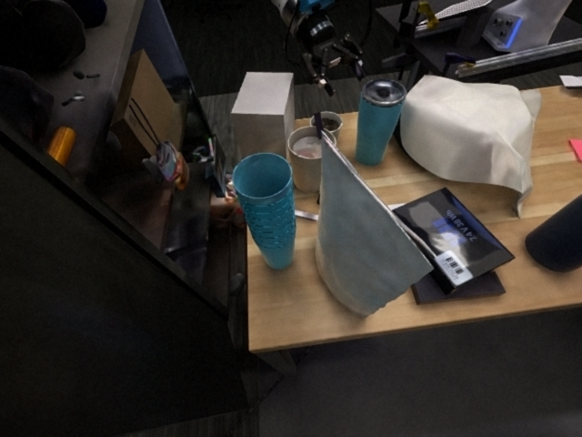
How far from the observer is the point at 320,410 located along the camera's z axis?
1244 millimetres

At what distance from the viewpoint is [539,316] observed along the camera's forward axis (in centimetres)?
138.7

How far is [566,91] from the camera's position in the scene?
2.567ft

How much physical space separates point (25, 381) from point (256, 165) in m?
0.365

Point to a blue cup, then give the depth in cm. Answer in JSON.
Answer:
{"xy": [266, 183], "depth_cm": 41.6}

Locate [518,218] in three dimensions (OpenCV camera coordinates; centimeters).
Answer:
(47.7, 0.1, 57.0)

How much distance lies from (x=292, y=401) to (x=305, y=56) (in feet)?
4.530

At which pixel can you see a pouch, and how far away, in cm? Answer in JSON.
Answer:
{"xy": [378, 271], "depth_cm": 33.4}

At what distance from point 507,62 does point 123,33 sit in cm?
115.4

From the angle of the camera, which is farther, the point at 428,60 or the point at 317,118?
the point at 428,60

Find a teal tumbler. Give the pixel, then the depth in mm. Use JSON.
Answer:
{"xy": [377, 128], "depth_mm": 569}

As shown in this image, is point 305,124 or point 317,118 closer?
point 317,118

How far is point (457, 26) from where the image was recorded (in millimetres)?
943

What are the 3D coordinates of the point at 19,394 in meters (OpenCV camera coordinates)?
(-0.291, 0.189, 0.292)

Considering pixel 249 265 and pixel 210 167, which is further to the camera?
pixel 210 167

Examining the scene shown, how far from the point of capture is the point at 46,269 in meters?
0.392

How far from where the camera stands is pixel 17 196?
391 mm

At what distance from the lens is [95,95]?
683 mm

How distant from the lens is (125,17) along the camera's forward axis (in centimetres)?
83.7

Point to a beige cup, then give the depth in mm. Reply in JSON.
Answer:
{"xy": [306, 177], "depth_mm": 586}

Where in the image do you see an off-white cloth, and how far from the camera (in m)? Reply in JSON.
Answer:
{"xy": [450, 131], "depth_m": 0.539}

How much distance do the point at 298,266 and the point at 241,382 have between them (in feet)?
3.229
